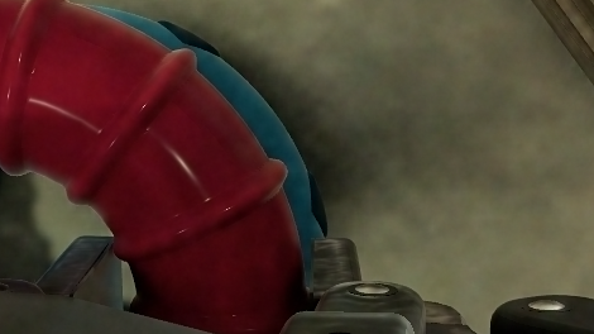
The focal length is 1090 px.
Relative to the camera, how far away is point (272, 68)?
0.211 m

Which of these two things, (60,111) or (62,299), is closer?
(62,299)

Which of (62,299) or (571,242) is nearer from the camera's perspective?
(62,299)

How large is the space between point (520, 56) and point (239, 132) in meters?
0.077

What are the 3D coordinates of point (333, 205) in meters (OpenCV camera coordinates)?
(0.007, 0.008, 0.215)

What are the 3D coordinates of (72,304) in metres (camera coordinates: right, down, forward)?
(-0.006, 0.004, 0.032)

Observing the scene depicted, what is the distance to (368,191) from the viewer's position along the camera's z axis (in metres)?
0.214

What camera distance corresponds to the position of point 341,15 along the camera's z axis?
210 mm

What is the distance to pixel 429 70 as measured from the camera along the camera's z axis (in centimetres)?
21.1

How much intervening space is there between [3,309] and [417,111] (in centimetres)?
18.5

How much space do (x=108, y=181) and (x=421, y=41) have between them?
83 mm

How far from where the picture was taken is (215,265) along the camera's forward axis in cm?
15.0

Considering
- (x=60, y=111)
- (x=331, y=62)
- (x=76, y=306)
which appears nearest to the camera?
(x=76, y=306)

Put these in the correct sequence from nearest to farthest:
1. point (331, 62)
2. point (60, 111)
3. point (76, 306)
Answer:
point (76, 306)
point (60, 111)
point (331, 62)

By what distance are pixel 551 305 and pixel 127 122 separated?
62 mm

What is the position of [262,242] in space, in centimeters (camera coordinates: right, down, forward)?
(-0.5, 1.0, 15.2)

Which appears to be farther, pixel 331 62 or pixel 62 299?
pixel 331 62

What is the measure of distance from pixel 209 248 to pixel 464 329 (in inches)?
1.53

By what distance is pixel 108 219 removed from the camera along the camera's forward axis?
15.5cm

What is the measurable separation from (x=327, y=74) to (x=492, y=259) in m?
0.049

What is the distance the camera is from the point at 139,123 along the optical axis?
0.146 metres

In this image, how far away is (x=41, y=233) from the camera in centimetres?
21.7

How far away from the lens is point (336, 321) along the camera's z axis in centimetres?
9.6
